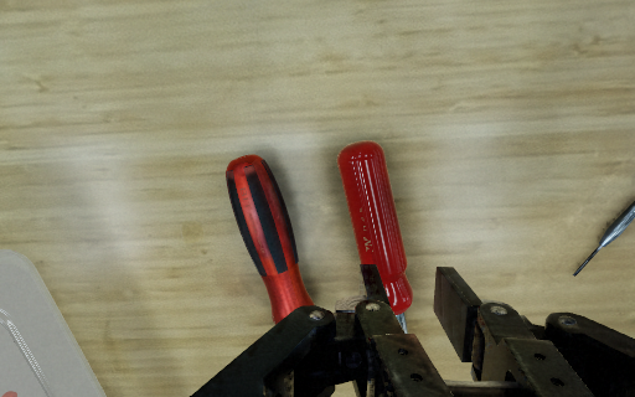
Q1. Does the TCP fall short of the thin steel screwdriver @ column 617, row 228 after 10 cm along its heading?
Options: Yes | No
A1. No

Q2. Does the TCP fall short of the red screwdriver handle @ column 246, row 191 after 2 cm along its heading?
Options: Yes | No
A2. Yes

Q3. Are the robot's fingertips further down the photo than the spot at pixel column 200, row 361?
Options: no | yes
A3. no

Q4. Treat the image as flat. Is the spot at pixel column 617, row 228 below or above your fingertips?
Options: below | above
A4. above

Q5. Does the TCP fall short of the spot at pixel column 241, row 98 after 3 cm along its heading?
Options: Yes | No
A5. Yes

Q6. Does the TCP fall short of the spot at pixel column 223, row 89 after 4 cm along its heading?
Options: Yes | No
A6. Yes

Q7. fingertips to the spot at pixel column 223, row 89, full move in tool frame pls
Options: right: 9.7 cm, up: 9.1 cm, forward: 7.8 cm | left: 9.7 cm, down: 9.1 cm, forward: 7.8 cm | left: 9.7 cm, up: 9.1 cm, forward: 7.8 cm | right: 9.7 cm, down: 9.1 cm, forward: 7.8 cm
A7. left: 9.7 cm, up: 9.1 cm, forward: 7.8 cm

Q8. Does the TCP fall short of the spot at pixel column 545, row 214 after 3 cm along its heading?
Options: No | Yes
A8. Yes

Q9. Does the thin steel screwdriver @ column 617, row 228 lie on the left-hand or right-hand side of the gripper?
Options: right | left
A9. right

